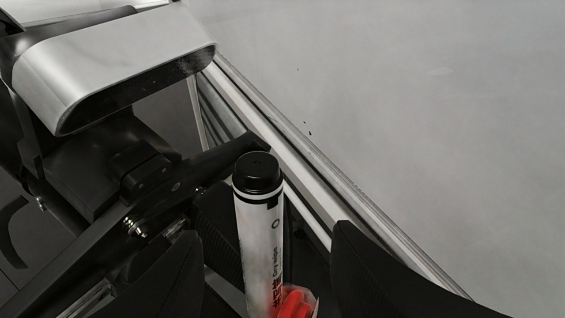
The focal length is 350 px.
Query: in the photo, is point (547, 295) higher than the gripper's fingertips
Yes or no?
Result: No.
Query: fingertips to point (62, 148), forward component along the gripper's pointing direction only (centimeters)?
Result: 4.5 centimeters or so.
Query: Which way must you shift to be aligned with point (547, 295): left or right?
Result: It's right for point (547, 295).
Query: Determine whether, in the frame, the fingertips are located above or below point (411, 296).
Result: The fingertips appear above point (411, 296) in the frame.
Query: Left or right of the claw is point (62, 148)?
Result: For point (62, 148), it's left.
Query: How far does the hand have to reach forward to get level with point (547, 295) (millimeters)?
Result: 7 millimeters in the pointing direction.
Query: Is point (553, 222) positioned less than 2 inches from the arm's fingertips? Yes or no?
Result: No.
